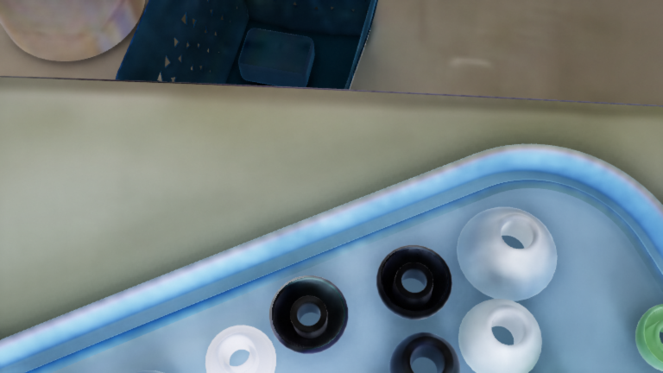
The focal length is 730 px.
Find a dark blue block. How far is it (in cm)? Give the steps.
Location: (274, 53)
Opposite edges: (240, 52), (312, 64)
Size in pixels = √((312 − 240)² + (64 − 52)²) = 73 px
True size ≈ 10.3 cm
Distance from the camera = focal length × true size / size in pixels = 730 × 10.3 / 73 = 103.0 cm
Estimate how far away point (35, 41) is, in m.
1.05
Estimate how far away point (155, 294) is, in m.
0.14
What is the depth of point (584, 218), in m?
0.14
